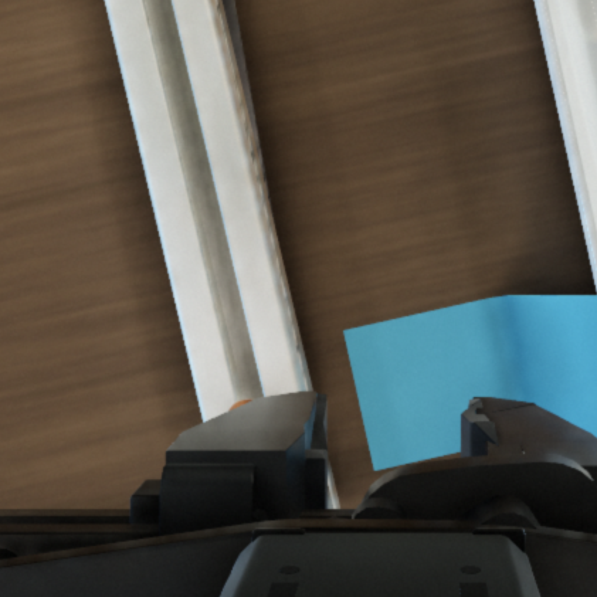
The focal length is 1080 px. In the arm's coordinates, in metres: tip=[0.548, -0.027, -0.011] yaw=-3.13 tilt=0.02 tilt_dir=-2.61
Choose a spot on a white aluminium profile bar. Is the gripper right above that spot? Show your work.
White aluminium profile bar: pixel (194, 220)
Where the gripper would land: (395, 400)
Gap right in the image ≈ -0.039 m
Gap up in the image ≈ 0.038 m
Image right, in the arm's axes = (cos(yaw), sin(yaw)) = (cos(-3.13), sin(-3.13)) = (-1.000, -0.012)
Image up, in the arm's axes = (-sin(yaw), cos(yaw)) = (0.012, -1.000)
Move = gap right × image right + gap up × image up = -0.039 × (-1.000, -0.012) + 0.038 × (0.012, -1.000) = (0.039, -0.038) m
New position = tip + move = (0.548, -0.027) + (0.039, -0.038) = (0.587, -0.065) m
Length of the move = √(0.039² + (-0.038)²) = 0.054 m
Lined up (within 0.02 m)? 0.054 ≥ 0.02, so no
